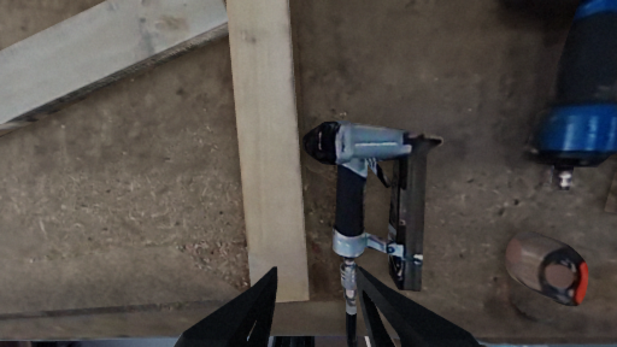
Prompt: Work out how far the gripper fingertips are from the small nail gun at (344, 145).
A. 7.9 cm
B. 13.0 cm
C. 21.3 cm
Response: B. 13.0 cm

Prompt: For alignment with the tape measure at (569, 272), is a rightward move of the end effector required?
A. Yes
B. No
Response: A. Yes

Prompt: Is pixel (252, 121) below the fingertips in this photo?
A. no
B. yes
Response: A. no

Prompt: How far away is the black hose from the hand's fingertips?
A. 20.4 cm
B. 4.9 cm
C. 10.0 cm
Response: A. 20.4 cm

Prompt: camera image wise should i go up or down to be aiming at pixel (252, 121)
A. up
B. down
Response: A. up

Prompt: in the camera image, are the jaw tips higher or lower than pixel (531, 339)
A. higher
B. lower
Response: A. higher

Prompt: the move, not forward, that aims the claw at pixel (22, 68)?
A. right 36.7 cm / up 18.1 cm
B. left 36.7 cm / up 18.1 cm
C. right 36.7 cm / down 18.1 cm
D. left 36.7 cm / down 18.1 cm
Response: B. left 36.7 cm / up 18.1 cm

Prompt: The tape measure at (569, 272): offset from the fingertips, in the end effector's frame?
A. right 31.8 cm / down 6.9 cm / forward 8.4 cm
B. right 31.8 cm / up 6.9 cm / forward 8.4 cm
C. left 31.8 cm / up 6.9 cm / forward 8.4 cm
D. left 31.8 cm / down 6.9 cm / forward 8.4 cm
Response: A. right 31.8 cm / down 6.9 cm / forward 8.4 cm

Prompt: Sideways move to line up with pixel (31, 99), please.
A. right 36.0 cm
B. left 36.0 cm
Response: B. left 36.0 cm

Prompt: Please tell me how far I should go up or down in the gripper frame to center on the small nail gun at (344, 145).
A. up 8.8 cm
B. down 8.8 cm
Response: A. up 8.8 cm

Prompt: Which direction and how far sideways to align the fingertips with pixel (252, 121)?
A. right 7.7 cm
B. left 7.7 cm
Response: B. left 7.7 cm

